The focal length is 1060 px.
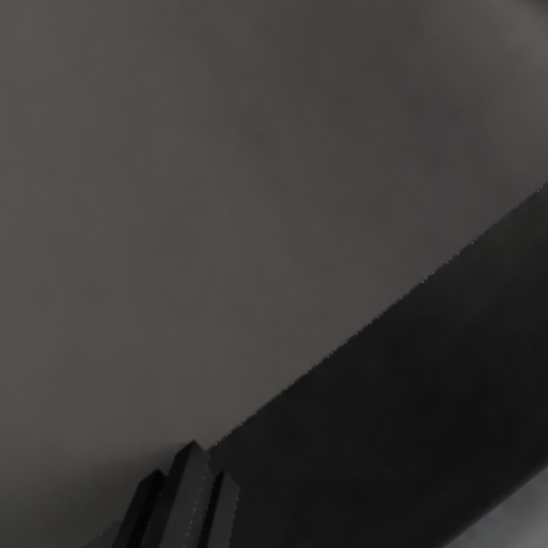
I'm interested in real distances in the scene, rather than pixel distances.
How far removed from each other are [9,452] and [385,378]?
53.6 centimetres

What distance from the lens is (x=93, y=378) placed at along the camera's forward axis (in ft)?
1.490

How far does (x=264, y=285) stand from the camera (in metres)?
0.443

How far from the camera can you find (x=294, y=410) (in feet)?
3.168

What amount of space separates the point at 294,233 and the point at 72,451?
130 millimetres

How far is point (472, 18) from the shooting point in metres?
0.416

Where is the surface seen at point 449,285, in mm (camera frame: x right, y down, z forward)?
(156, 10, 936)

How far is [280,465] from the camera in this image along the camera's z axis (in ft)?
3.204

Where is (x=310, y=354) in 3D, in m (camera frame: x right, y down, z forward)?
(0.016, 0.033, 0.448)

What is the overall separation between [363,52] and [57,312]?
0.539 ft

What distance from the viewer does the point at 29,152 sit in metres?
0.436

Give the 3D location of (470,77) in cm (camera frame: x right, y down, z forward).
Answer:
(8.0, -8.0, 42.1)

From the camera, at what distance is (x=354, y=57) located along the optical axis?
42.2 centimetres

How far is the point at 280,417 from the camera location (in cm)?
96.7

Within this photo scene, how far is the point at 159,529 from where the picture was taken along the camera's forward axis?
0.380 metres
